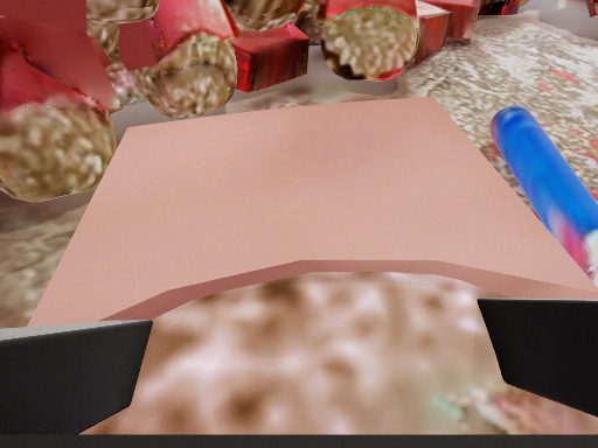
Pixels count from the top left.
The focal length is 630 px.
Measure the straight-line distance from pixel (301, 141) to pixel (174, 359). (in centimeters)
4.4
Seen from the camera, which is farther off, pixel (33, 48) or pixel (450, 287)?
pixel (33, 48)
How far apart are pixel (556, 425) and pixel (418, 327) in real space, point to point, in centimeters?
1.9
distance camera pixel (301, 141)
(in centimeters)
10.6
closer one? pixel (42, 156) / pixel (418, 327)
pixel (418, 327)
